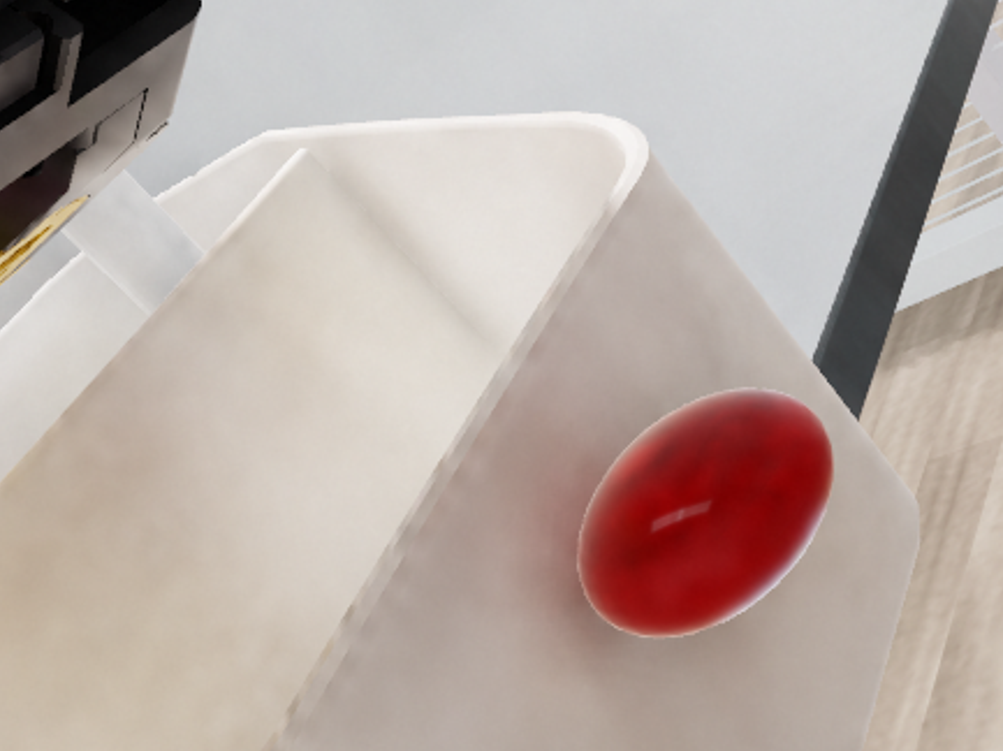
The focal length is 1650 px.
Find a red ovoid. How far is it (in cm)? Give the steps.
Location: (719, 552)
Edges: (601, 616), (809, 408)
Apparent span = √((809 - 601)² + (616 - 408)²) = 294 px
Real span ≈ 2.9 cm
Distance from the camera = focal length × real span / apparent span = 1650 × 2.9 / 294 = 16.3 cm
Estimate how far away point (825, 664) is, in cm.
20.0
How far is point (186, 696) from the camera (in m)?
0.195
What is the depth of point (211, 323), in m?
0.217
